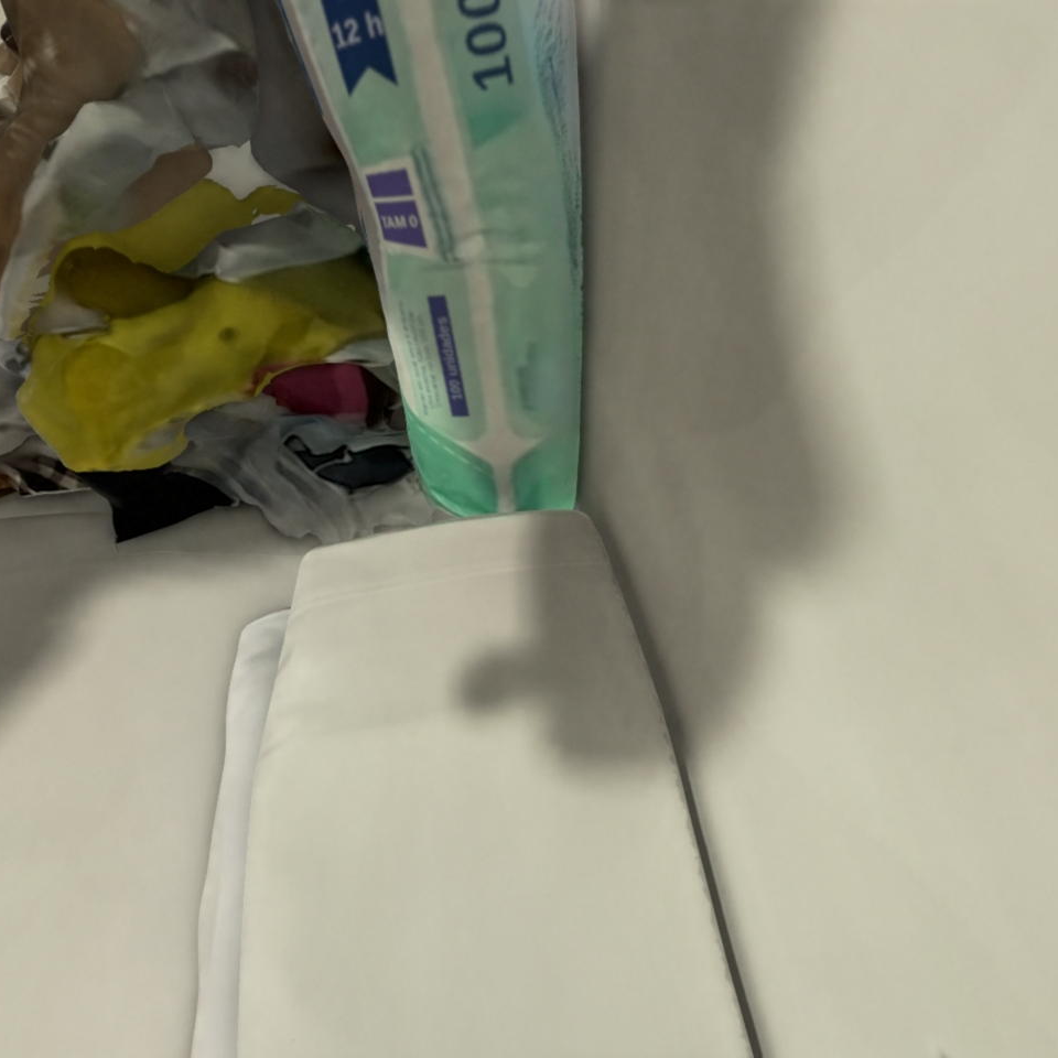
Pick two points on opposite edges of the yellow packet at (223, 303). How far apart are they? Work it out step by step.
True size ~ 22.0 cm
Opposite edges: (16, 394), (363, 242)
Size in pixels = sqrt((363 - 16)**2 + (394 - 242)**2) = 379 px
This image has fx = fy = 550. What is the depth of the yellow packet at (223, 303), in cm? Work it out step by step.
Depth = focal length * true size / size in pixels = 550 * 22.0 / 379 = 31.9 cm
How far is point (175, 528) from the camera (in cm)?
40.6
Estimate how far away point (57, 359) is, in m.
0.301
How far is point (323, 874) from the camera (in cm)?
21.4
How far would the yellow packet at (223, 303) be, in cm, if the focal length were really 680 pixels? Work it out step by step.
Depth = focal length * true size / size in pixels = 680 * 22.0 / 379 = 39.5 cm
